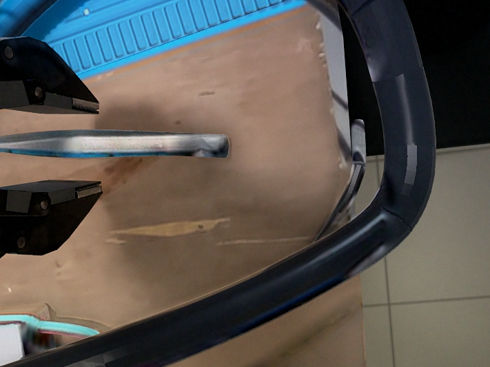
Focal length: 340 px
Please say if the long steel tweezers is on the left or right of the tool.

Right

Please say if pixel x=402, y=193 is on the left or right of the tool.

Right

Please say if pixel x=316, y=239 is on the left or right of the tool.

Right

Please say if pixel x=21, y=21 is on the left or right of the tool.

Left

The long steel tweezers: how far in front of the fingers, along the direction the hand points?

About 2.6 cm

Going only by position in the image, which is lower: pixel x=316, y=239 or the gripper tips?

Pixel x=316, y=239

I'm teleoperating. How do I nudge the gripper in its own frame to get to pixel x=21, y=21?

Left by 3.2 cm, then up by 6.3 cm, then forward by 1.6 cm

